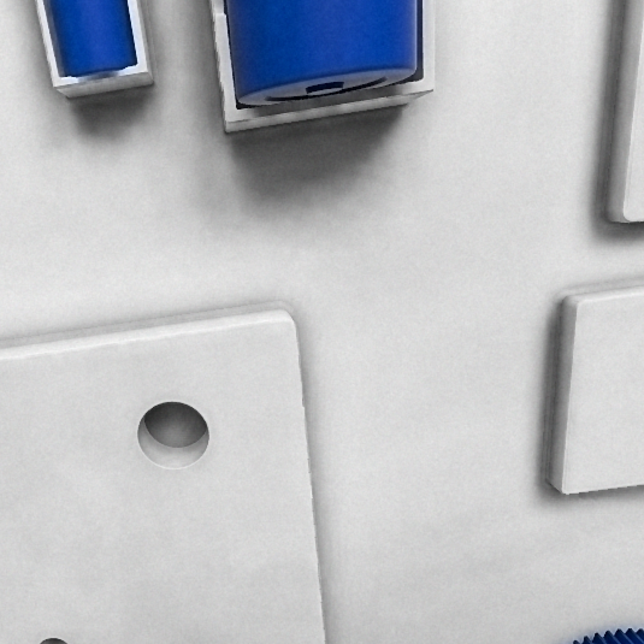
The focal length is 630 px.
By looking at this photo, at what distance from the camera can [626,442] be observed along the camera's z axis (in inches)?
6.65

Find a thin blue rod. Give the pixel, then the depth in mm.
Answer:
(95,15), 127 mm

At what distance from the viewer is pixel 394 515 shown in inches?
6.79

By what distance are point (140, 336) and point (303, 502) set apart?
57mm

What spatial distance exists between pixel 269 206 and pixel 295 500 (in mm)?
69

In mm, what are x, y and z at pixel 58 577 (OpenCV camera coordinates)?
(-68, 66, 146)

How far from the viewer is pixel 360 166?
0.508 ft

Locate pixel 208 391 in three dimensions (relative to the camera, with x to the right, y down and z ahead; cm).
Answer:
(-2.7, 1.7, 14.4)

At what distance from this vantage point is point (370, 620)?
17.8 centimetres

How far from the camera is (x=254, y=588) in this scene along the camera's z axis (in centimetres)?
15.5

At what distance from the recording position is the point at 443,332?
0.165 m

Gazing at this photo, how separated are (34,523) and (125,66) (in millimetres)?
103

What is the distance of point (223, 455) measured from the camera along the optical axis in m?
0.147

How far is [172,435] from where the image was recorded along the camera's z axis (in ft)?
0.519
